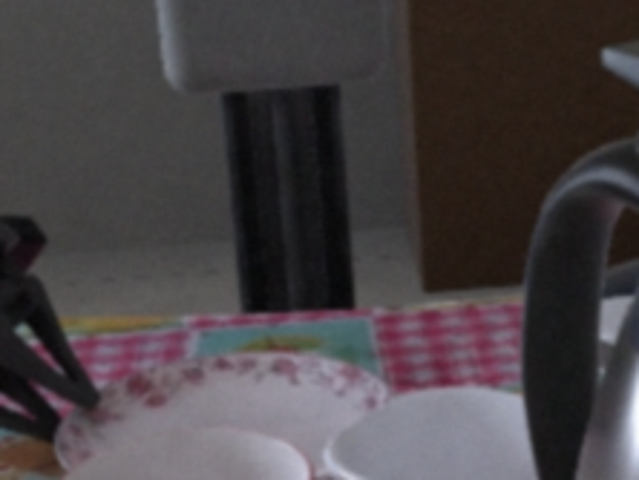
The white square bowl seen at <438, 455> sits 75.0 cm from the camera.
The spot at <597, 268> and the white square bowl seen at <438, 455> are 27.3 cm apart.
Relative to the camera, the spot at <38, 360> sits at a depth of 82.0 cm.
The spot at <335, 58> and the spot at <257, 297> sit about 26.6 cm from each other.
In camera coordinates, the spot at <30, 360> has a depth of 81.4 cm.
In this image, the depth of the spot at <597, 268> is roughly 49.6 cm.
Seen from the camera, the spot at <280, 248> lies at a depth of 136.8 cm.
